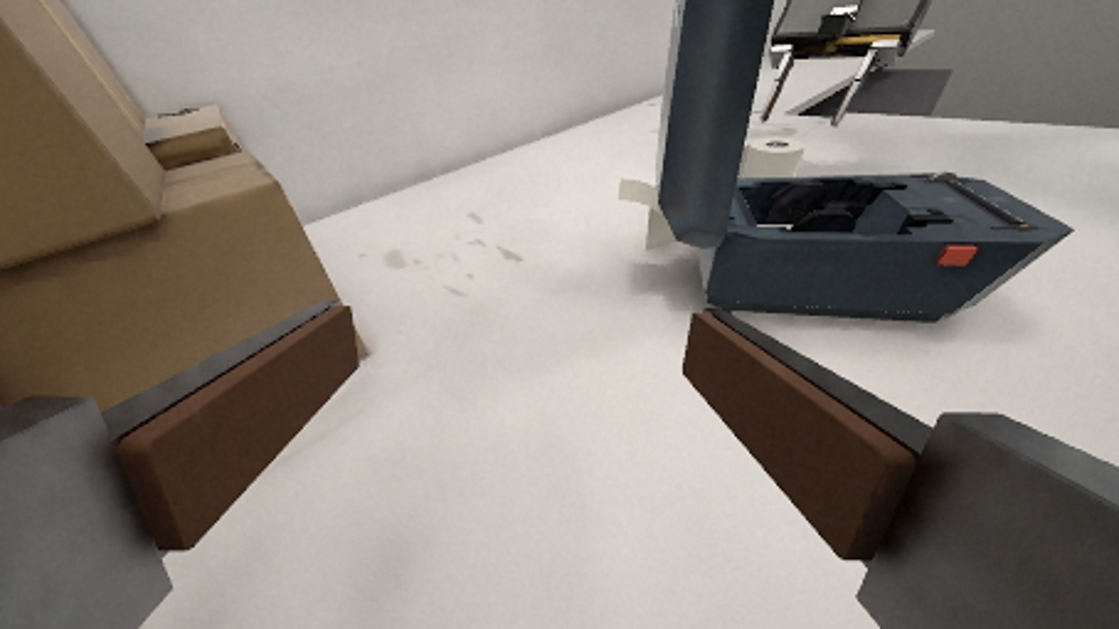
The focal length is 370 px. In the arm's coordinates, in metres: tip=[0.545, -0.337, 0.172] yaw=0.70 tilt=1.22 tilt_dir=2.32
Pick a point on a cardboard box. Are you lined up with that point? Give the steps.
Cardboard box: at (171, 144)
Spot straight below the gripper: (564, 595)
Offset right in the picture ≈ -0.332 m
Offset up in the picture ≈ 0.303 m
Picture right, in the arm's axes = (cos(yaw), sin(yaw)) = (cos(0.70), sin(0.70)) = (0.765, 0.644)
Picture up, in the arm's axes = (-sin(yaw), cos(yaw)) = (-0.644, 0.765)
Move = offset right × picture right + offset up × picture up = -0.332 × (0.765, 0.644) + 0.303 × (-0.644, 0.765) = (-0.449, 0.018) m
Goal = tip + move = (0.545, -0.337) + (-0.449, 0.018) = (0.096, -0.319) m
Distance to move = √((-0.449)² + 0.018²) = 0.449 m
Lined up (within 0.02 m)? 0.449 ≥ 0.02, so no
